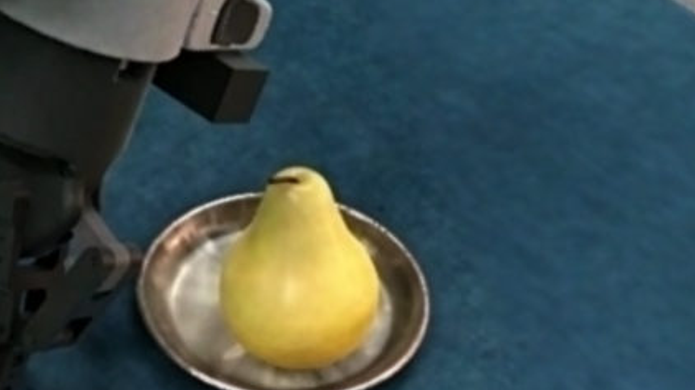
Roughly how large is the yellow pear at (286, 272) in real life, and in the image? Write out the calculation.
Physical size: about 7.4 cm
Opposite edges: (255, 217), (337, 360)
Size in the image = sqrt((337 - 255)^2 + (360 - 217)^2) = 165 px
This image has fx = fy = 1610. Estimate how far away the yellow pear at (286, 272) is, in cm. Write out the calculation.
Distance from the camera = focal length * physical size / size in the image = 1610 * 7.4 / 165 = 72.2 cm
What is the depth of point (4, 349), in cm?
67.8
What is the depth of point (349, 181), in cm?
84.2
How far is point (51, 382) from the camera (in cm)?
74.2
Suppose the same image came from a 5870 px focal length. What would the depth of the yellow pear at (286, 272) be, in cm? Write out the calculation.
Distance from the camera = focal length * physical size / size in the image = 5870 * 7.4 / 165 = 263.3 cm
